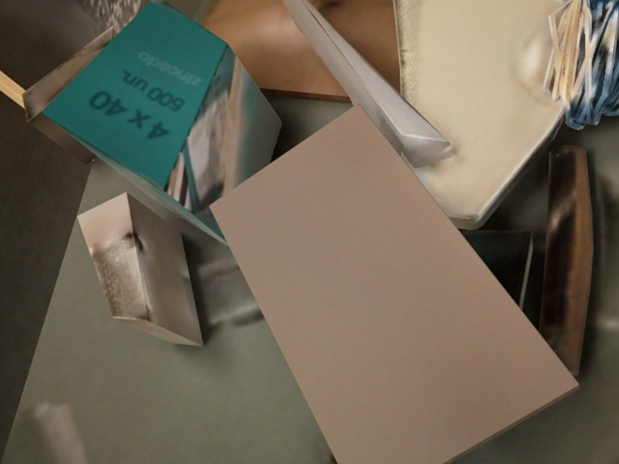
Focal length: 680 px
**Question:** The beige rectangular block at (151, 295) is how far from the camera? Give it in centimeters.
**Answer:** about 43.7 centimetres

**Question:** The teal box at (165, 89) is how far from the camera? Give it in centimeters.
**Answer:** about 43.3 centimetres

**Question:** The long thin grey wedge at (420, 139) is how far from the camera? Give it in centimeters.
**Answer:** about 38.9 centimetres

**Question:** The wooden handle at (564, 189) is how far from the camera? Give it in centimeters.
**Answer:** about 42.4 centimetres

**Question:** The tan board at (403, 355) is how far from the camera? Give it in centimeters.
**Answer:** about 33.8 centimetres

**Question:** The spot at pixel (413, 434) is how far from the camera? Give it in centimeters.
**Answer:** about 32.3 centimetres

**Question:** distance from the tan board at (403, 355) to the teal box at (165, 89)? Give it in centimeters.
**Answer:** about 22.5 centimetres

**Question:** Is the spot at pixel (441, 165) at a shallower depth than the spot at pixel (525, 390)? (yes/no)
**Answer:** no

